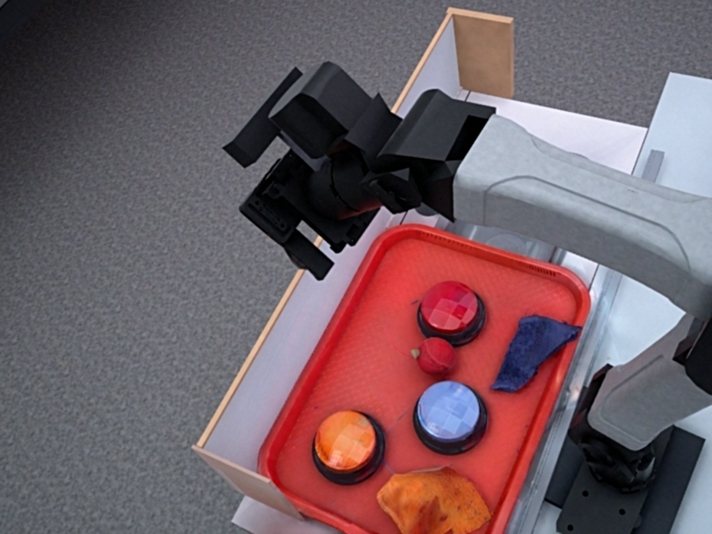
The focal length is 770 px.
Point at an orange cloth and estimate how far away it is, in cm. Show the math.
Location: (431, 490)
Endpoints: (377, 499), (484, 499)
Span in pixels = 484 − 377 = 107 px
Real span ≈ 12.3 cm
Distance = focal length × real span / span in pixels = 770 × 12.3 / 107 = 88.5 cm
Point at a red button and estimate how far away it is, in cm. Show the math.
Location: (443, 314)
Endpoints: (420, 303), (484, 323)
Span in pixels = √((484 − 420)² + (323 − 303)²) = 67 px
Real span ≈ 8.5 cm
Distance = focal length × real span / span in pixels = 770 × 8.5 / 67 = 97.7 cm
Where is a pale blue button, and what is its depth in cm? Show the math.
Location: (459, 416)
Endpoints: (424, 445), (477, 392)
Span in pixels = √((477 − 424)² + (445 − 392)²) = 75 px
Real span ≈ 8.9 cm
Distance = focal length × real span / span in pixels = 770 × 8.9 / 75 = 91.4 cm
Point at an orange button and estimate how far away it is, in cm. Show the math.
Location: (351, 453)
Endpoints: (348, 410), (348, 485)
Span in pixels = 485 − 410 = 75 px
Real span ≈ 8.4 cm
Distance = focal length × real span / span in pixels = 770 × 8.4 / 75 = 86.2 cm
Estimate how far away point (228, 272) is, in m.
2.029
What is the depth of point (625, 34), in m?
2.269
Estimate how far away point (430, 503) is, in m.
0.852
